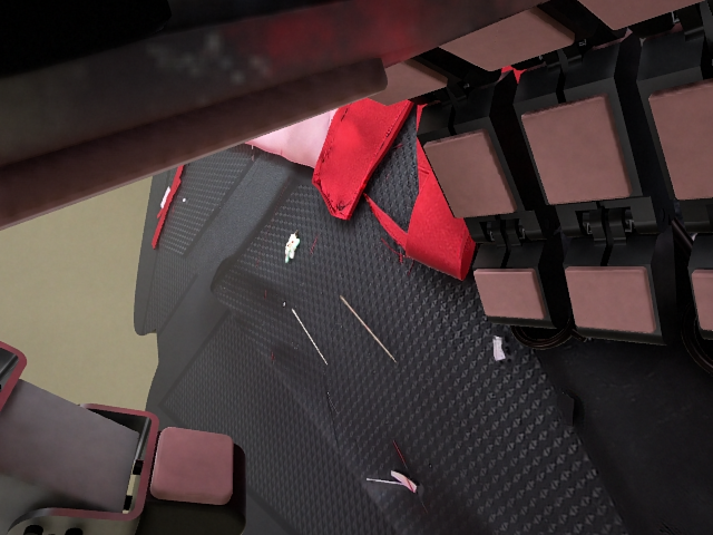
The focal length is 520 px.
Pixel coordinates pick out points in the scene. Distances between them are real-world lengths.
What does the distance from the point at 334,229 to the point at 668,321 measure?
0.190m

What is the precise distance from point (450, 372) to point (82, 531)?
0.154 metres

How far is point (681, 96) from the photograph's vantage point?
11.4cm

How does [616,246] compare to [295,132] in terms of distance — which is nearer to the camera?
[616,246]

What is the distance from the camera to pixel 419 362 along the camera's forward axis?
244mm

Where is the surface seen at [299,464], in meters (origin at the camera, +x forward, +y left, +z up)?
(0.303, 0.034, -0.116)

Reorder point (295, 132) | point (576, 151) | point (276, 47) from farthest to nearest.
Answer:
point (295, 132)
point (576, 151)
point (276, 47)

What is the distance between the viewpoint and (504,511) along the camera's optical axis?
0.664 ft

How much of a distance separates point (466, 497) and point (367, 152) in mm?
176

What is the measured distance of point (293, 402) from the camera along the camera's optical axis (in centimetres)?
31.5

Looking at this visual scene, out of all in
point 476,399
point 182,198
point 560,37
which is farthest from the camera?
point 182,198

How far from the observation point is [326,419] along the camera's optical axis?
11.40 inches

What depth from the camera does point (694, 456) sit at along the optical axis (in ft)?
0.518

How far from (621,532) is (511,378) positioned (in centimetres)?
6.2

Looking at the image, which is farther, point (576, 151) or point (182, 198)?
point (182, 198)

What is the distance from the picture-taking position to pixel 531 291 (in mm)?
175

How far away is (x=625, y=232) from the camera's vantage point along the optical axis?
15.4cm

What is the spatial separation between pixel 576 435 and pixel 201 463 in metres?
0.130

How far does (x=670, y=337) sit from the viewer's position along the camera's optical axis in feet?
0.512

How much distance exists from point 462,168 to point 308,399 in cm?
18.8

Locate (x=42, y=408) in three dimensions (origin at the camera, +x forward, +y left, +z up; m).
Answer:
(0.130, 0.079, -0.036)

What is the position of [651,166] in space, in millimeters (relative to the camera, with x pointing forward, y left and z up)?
(143, -82, 28)

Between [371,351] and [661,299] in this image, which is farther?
[371,351]
